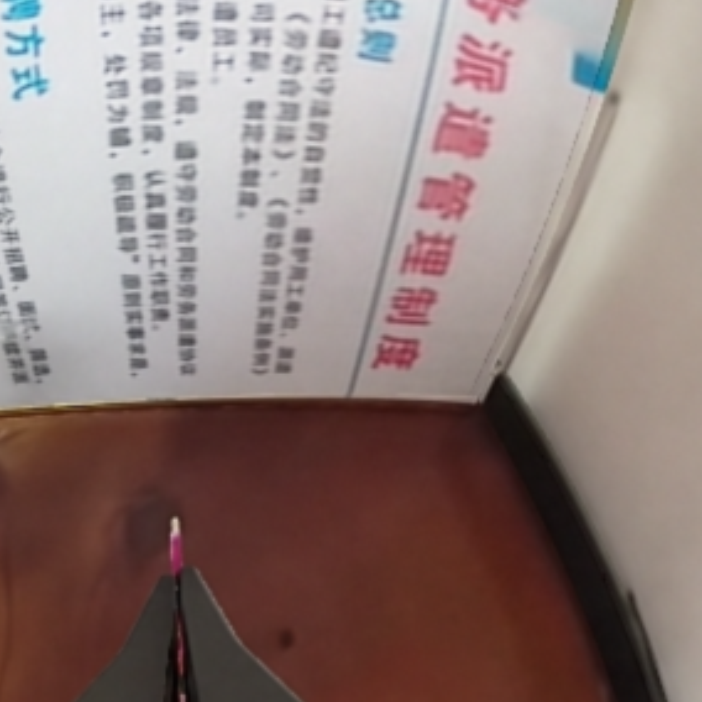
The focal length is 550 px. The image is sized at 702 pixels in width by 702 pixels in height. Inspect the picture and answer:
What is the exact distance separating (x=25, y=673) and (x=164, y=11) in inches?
11.49

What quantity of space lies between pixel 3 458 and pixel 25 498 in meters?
0.03

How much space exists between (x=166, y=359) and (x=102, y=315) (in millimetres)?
47

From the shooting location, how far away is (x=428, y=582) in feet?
0.90

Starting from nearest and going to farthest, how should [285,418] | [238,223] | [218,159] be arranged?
[218,159] → [238,223] → [285,418]

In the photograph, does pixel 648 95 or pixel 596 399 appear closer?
pixel 648 95

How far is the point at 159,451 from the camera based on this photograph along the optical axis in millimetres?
298

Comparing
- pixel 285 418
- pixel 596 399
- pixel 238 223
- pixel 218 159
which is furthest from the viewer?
pixel 285 418

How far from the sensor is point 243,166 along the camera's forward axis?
24.0cm

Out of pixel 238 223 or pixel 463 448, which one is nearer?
pixel 238 223

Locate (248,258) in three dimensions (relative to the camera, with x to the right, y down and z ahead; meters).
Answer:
(-0.049, -0.047, 0.272)

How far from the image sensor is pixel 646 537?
263 millimetres

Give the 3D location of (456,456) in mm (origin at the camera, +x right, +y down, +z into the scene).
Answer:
(68, 64, 348)

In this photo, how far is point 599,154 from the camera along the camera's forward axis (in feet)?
0.94

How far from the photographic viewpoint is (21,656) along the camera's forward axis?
0.625ft

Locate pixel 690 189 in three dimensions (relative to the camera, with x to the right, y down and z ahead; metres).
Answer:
(0.166, -0.090, 0.235)

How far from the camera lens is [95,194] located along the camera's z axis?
226 mm

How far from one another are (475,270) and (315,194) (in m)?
0.10

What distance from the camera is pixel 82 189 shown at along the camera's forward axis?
222 mm

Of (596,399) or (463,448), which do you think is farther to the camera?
(463,448)

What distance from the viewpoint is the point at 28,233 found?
0.23 metres

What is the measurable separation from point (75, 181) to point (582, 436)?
0.30 metres

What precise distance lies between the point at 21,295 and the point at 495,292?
0.848 ft
